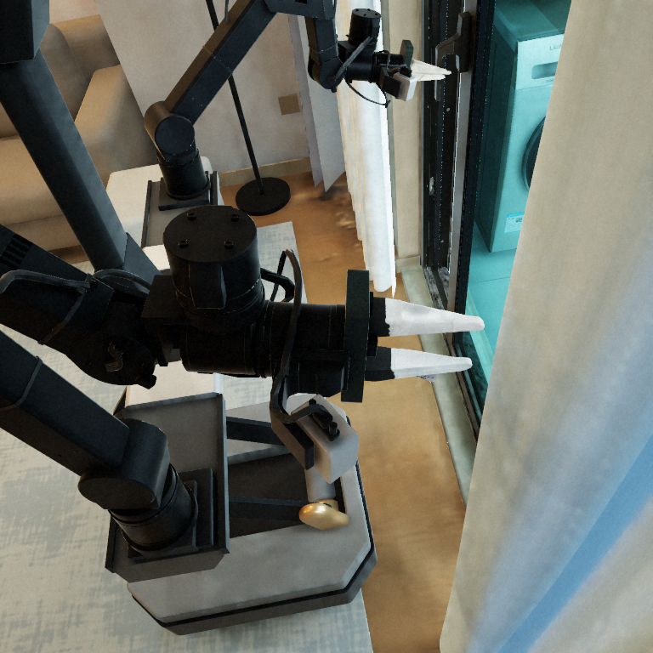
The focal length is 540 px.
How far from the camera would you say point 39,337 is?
approx. 0.37 meters
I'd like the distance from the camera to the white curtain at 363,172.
approx. 1.70 meters
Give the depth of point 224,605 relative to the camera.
approx. 1.25 meters
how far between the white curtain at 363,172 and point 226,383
approx. 0.87 meters
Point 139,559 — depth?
approx. 0.64 meters
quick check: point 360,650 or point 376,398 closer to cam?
point 360,650
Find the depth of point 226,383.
approx. 1.94 meters
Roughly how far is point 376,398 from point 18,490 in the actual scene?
approx. 1.22 meters
